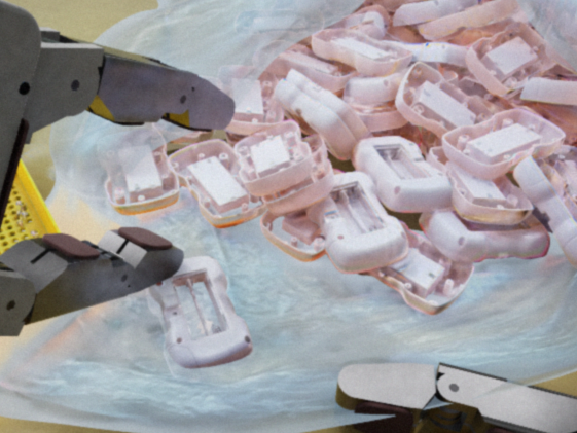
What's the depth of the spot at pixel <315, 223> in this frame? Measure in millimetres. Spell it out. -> four hundred fifty-six millimetres
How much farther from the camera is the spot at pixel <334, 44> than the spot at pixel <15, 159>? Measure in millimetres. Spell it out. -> three hundred eleven millimetres
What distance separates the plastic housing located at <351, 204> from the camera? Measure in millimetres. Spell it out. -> four hundred sixty-one millimetres
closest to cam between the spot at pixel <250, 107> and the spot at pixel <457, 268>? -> the spot at pixel <457, 268>
